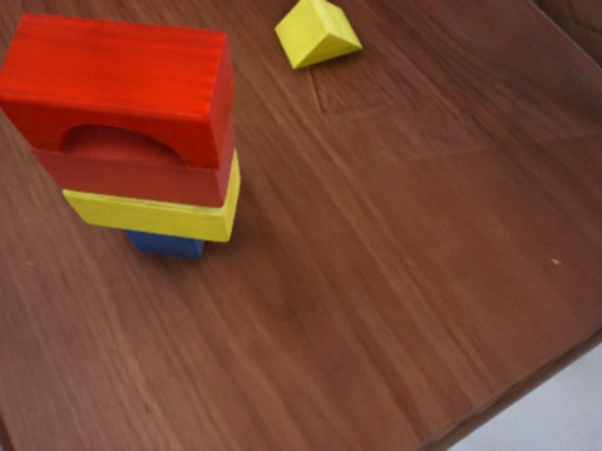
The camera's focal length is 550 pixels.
**Check: the red arch block at (169, 102) nearer than 7 cm to camera? Return a boolean.**
False

**Give me the range from the camera to the point at (100, 43).**
Along the camera's viewing axis, the point at (100, 43) is 15.0 cm out.

**which is nearer, the point at (67, 43) or the point at (337, 38)**
Between the point at (337, 38) and the point at (67, 43), the nearer to the camera turns out to be the point at (67, 43).

